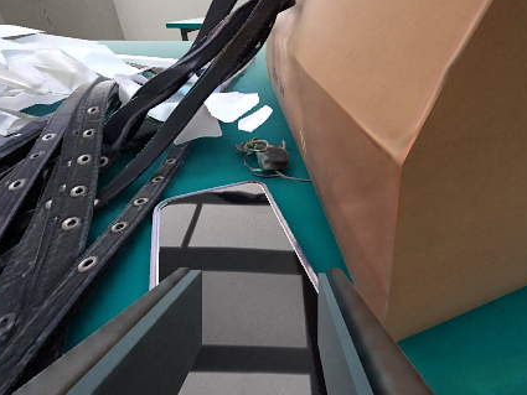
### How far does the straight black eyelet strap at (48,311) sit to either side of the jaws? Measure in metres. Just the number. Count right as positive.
-0.099

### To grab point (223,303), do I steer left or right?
left

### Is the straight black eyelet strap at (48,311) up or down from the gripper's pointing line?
down

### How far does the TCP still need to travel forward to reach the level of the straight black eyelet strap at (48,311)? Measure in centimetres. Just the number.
4.2

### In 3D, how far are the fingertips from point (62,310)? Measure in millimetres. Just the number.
103

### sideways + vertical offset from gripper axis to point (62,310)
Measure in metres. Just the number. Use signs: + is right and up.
-0.092, -0.022

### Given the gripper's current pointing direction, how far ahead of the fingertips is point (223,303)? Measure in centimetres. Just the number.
4.8

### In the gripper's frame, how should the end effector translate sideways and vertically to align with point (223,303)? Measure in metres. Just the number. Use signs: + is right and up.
-0.022, -0.023

